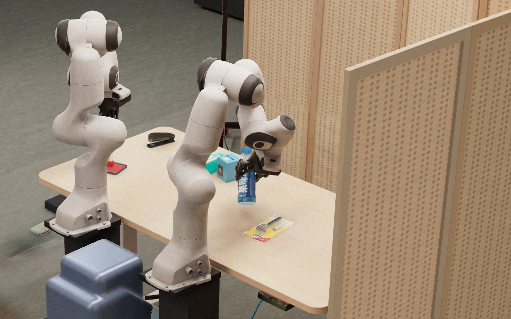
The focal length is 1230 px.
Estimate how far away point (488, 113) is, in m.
3.53
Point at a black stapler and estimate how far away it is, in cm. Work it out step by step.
Pixel: (166, 140)
Edges: (148, 141), (174, 134)
Span in the image = sqrt((174 - 148)**2 + (141 - 134)**2) = 27 px
Physical span ~ 11.4 cm
Distance from the camera = focal length * physical span / span in the image = 1230 * 11.4 / 27 = 519.3 cm
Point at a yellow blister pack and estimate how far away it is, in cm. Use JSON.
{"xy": [256, 233], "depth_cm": 429.0}
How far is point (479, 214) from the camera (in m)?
3.67
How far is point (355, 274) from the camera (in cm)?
327.1
